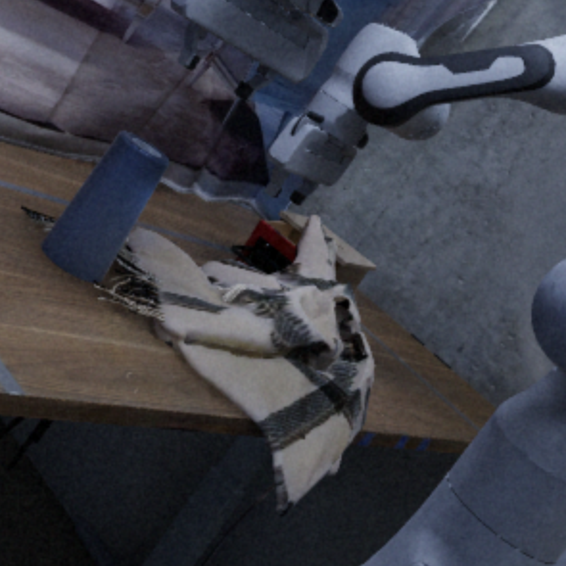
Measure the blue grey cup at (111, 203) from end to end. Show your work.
Actual size ≈ 18.3 cm
Endpoints: (65, 270), (153, 145)
Apparent size = sqrt((153 - 65)^2 + (270 - 145)^2) = 153 px
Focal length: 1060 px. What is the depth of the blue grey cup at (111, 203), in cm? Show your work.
Depth = focal length * actual size / apparent size = 1060 * 18.3 / 153 = 126.8 cm
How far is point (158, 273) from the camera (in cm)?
134.0
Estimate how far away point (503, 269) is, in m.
2.005
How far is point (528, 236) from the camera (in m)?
1.992
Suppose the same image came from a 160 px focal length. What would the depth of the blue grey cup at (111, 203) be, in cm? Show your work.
Depth = focal length * actual size / apparent size = 160 * 18.3 / 153 = 19.1 cm
